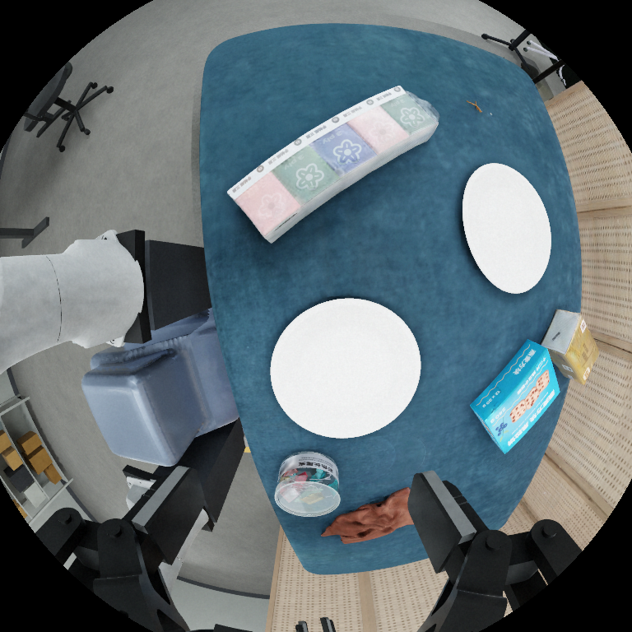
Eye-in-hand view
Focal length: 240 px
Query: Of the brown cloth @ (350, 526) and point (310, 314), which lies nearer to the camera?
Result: That would be point (310, 314).
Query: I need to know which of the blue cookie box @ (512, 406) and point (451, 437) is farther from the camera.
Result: Looks like point (451, 437).
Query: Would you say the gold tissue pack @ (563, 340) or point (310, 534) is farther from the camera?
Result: Probably point (310, 534).
